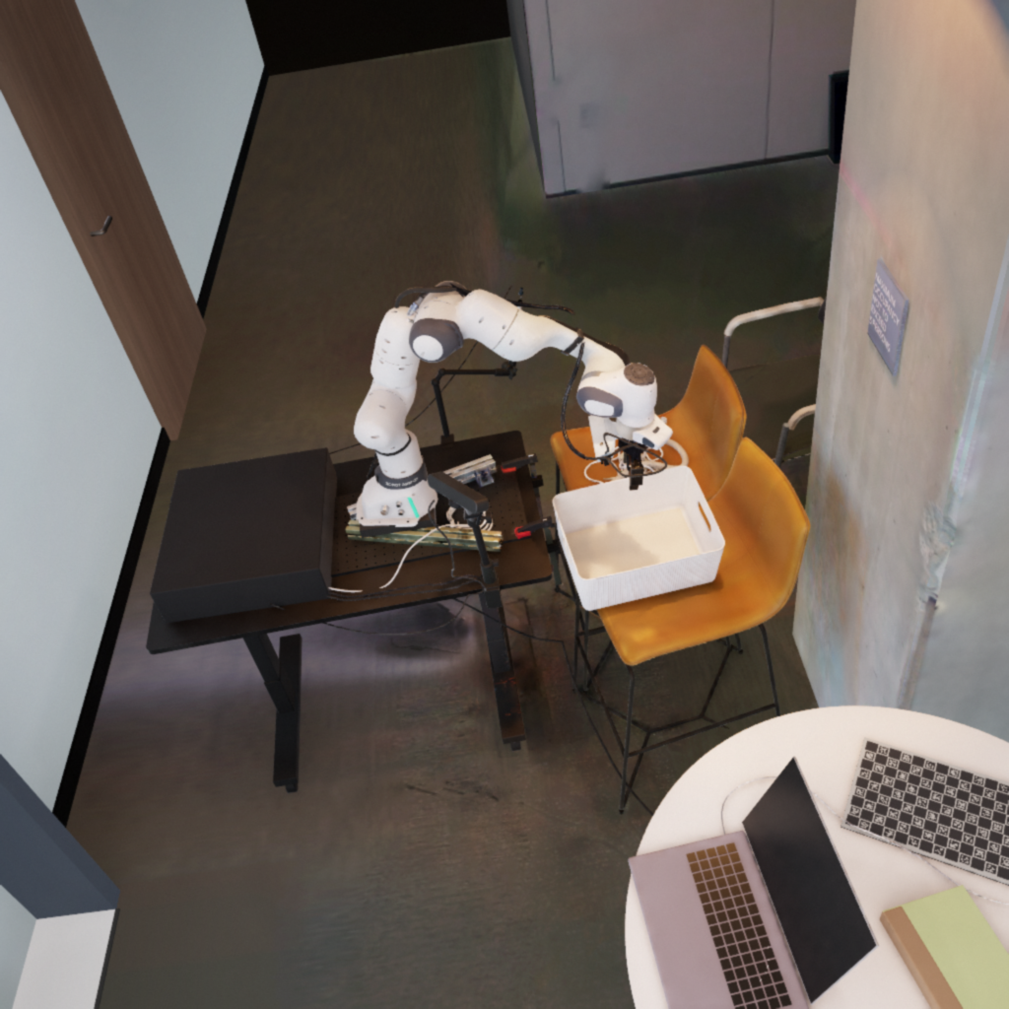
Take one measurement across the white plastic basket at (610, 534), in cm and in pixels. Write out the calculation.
Real size ≈ 40.0 cm
Opposite edges: (564, 554), (715, 518)
Size in the image = √((715 - 564)² + (554 - 518)²) = 155 px
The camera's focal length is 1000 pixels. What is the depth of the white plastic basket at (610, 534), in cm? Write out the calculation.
Distance = focal length · real size / size in the image = 1000 · 40.0 / 155 = 258.1 cm
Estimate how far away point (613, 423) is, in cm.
236.7
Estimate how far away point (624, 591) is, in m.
2.555
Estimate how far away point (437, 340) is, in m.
2.181
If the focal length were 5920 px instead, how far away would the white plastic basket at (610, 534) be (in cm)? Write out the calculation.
Distance = focal length · real size / size in the image = 5920 · 40.0 / 155 = 1527.7 cm
